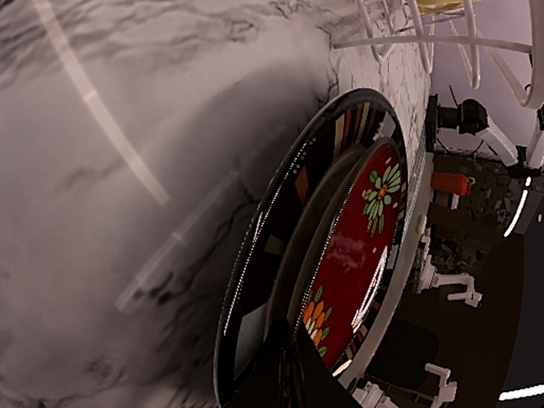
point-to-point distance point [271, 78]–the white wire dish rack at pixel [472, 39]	95 mm
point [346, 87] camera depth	136 mm
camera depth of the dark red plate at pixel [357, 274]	168 mm
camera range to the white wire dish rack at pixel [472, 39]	58 mm
